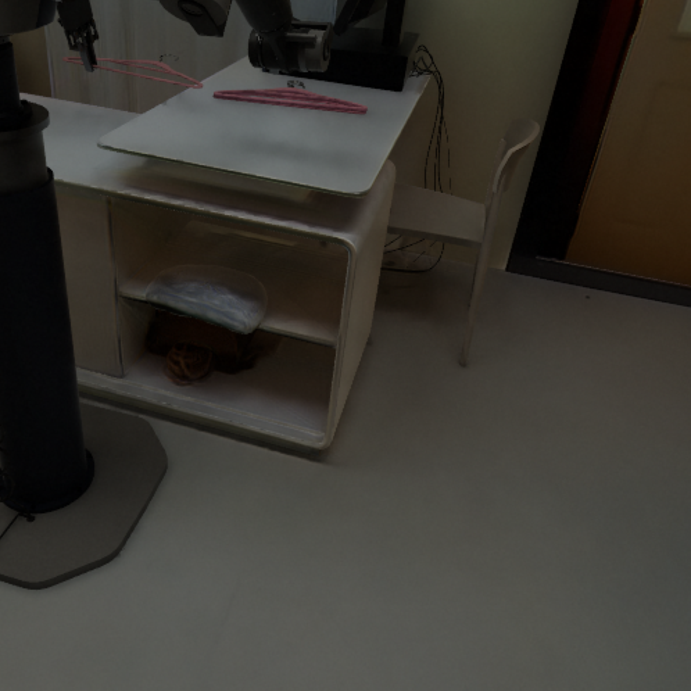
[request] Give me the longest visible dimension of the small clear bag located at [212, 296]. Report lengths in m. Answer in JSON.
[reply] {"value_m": 0.29}
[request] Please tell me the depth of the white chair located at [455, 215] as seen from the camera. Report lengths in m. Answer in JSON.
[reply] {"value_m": 2.05}
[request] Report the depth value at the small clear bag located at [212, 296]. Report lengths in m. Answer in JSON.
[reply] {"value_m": 1.55}
